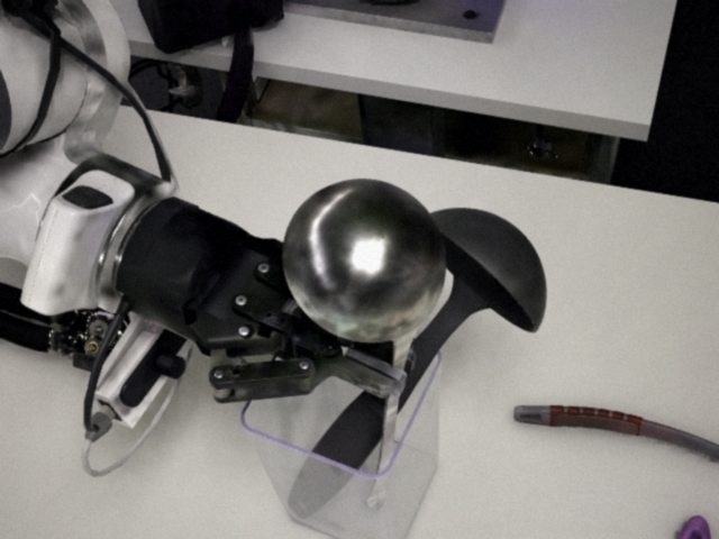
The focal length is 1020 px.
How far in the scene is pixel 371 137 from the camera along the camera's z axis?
1282 mm

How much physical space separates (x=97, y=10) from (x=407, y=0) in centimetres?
54.2

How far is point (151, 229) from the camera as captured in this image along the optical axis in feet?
1.937

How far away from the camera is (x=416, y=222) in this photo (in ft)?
1.729

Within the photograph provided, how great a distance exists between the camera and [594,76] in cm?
101.8

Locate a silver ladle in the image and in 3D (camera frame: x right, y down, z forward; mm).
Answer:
(371, 301), at (6, 16, 515)

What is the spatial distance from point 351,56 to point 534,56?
18.8 centimetres

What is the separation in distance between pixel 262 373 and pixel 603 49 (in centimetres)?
62.5

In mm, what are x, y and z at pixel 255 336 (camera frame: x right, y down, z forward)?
(-59, 38, 585)

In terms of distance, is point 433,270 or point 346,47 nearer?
point 433,270

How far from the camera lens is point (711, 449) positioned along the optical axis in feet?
2.523

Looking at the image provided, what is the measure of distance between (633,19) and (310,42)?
33.7 cm

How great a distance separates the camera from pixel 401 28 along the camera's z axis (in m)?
1.075

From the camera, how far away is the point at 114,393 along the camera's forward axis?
0.642m

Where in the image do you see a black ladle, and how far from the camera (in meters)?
(479,275), 0.649 meters

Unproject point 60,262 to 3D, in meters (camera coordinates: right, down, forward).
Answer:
(-0.160, -0.004, 0.547)

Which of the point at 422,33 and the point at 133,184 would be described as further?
the point at 422,33

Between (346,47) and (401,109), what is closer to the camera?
(346,47)

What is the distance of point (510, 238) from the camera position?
580 millimetres
